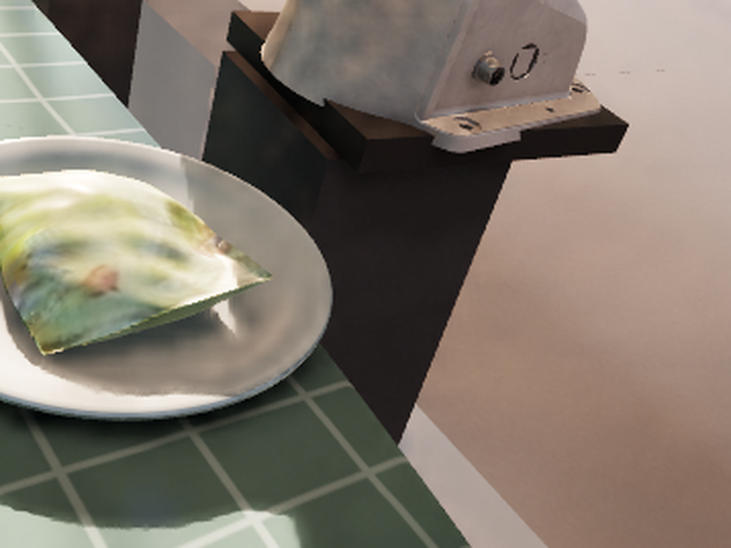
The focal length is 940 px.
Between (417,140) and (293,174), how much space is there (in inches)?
3.05

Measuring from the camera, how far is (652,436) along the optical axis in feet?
4.939

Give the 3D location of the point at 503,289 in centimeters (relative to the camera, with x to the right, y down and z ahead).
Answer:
(24.9, 2.8, 174.2)

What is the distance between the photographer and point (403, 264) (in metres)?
0.603

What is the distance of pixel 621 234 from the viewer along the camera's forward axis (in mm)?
2047

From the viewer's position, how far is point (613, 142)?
61.5 centimetres

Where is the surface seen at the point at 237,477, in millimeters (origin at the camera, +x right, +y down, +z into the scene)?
(-42, 67, 309)

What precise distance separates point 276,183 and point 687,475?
3.584 feet

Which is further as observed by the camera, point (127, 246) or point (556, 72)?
point (556, 72)

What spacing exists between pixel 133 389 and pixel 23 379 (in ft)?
0.120

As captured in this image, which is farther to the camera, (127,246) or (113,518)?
(127,246)

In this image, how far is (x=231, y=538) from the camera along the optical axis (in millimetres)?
288

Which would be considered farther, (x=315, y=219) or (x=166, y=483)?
(x=315, y=219)

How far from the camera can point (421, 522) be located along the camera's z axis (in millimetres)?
315

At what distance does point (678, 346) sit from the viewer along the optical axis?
1.740 meters

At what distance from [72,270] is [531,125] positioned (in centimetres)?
32.1

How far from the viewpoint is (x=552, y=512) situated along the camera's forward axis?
130.9cm
